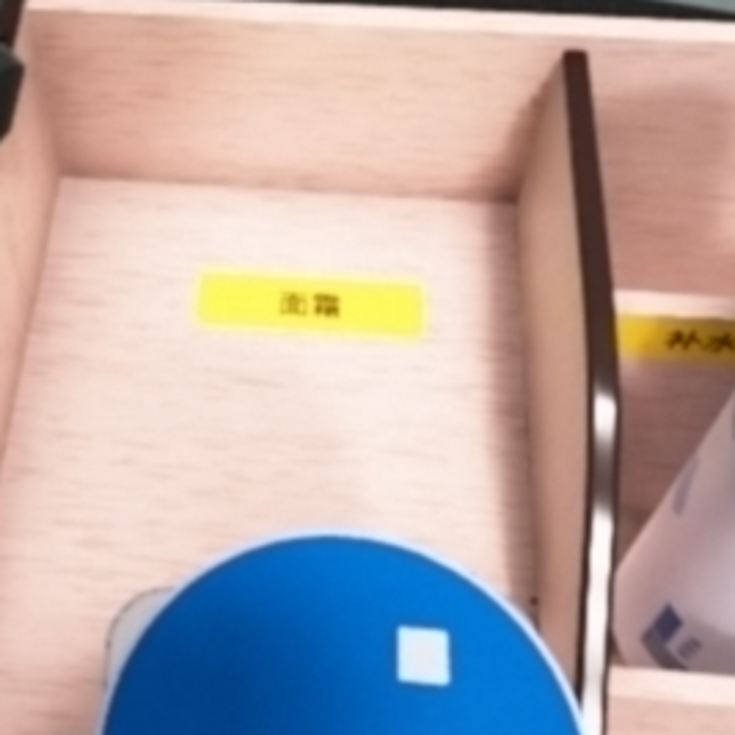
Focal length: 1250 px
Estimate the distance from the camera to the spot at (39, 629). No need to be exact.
23 cm

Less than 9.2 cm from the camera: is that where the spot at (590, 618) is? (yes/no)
no

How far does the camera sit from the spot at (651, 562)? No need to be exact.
25 cm

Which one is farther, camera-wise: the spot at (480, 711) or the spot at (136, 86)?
the spot at (136, 86)

